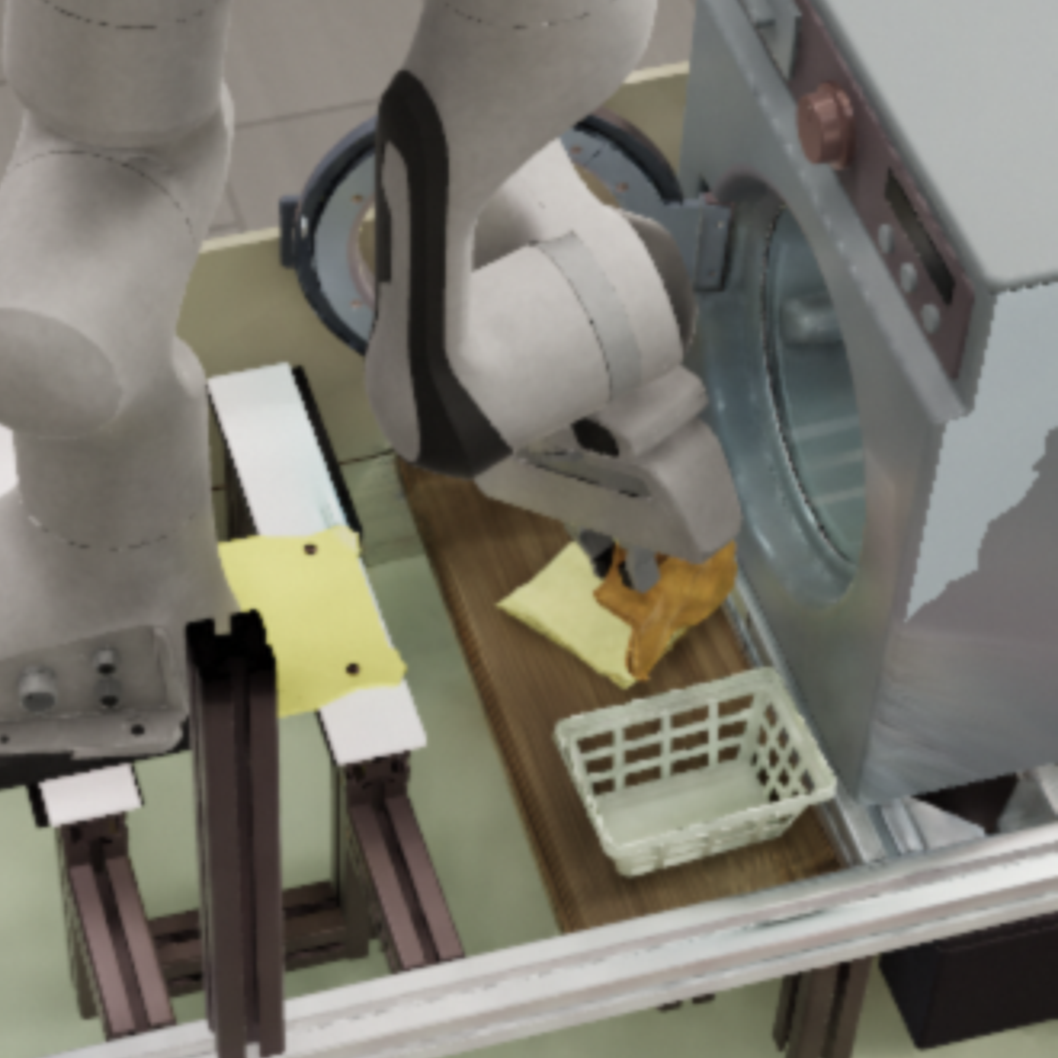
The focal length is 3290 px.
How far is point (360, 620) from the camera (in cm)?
201.0
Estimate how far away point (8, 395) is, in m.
1.65
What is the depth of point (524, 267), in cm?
173.8
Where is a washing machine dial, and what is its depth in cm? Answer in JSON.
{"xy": [835, 149], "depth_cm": 180.5}
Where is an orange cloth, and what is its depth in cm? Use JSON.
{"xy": [678, 604], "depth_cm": 196.9}
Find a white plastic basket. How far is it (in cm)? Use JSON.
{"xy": [668, 828], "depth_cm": 202.8}
